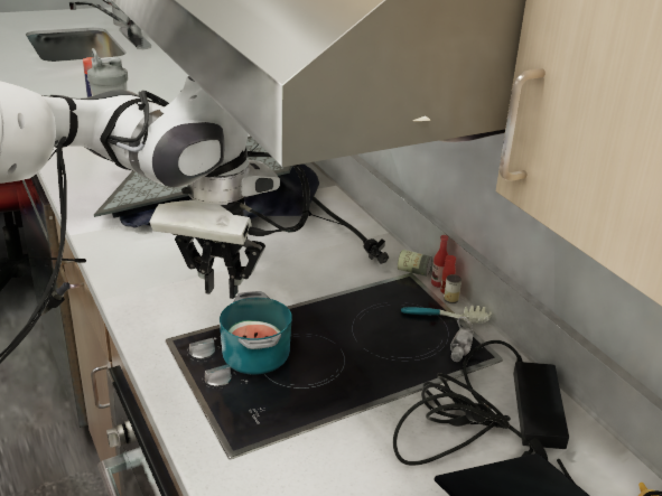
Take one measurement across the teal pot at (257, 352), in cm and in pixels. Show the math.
Real size ≈ 10.9 cm
Edges: (220, 333), (290, 333)
Apparent size = 290 − 220 = 70 px
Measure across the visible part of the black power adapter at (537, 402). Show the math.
Real size ≈ 7.4 cm
Edges: (517, 405), (562, 399)
Apparent size = √((562 − 517)² + (405 − 399)²) = 45 px
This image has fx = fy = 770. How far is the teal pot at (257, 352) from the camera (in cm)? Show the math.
Distance = focal length × real size ÷ apparent size = 770 × 10.9 ÷ 70 = 119.9 cm
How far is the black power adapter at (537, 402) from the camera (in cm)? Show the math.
Distance = focal length × real size ÷ apparent size = 770 × 7.4 ÷ 45 = 126.6 cm
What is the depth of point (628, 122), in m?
0.62
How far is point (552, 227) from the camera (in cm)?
72.9
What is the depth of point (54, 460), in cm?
216.7
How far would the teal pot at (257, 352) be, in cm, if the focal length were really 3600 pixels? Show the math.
Distance = focal length × real size ÷ apparent size = 3600 × 10.9 ÷ 70 = 560.6 cm
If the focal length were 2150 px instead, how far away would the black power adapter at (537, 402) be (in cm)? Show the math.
Distance = focal length × real size ÷ apparent size = 2150 × 7.4 ÷ 45 = 353.6 cm
